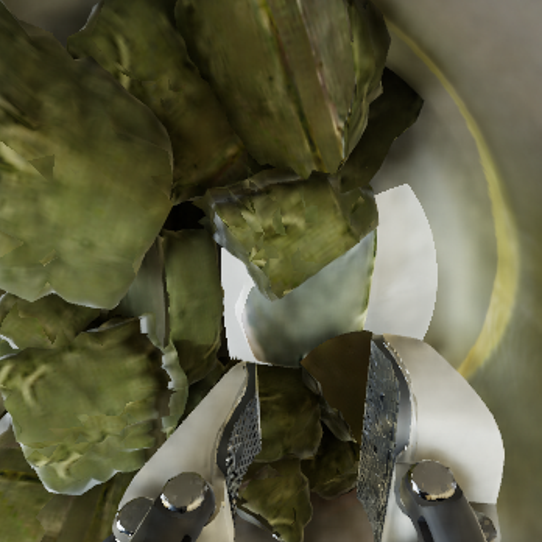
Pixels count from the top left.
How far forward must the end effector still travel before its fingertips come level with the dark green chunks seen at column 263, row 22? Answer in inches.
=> Estimated 1.3 in.
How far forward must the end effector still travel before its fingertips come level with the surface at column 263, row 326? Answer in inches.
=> Estimated 2.0 in.
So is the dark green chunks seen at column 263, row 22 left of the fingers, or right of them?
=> Hmm, left.
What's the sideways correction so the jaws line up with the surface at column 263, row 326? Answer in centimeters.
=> 2.1 cm left or so.
